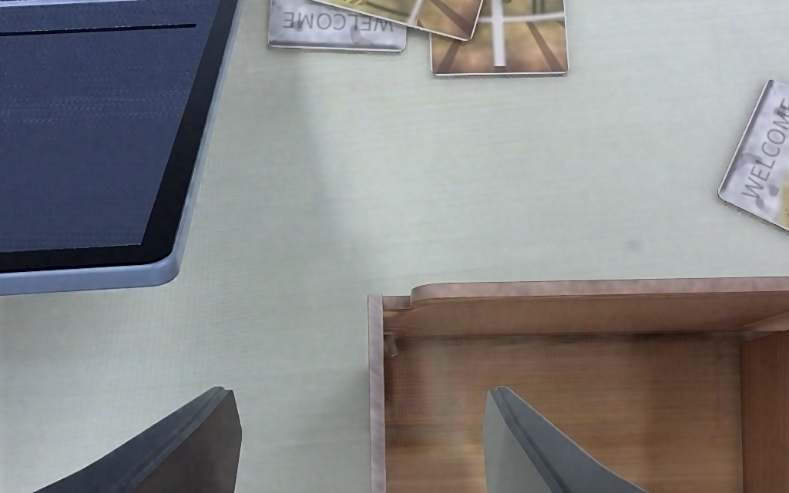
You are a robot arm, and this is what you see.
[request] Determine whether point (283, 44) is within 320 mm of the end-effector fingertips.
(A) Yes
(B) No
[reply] (A)
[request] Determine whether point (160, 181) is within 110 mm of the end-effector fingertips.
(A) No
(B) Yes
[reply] (B)
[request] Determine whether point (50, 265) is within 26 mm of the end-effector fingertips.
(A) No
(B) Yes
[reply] (A)
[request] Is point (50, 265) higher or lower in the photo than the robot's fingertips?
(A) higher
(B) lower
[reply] (A)
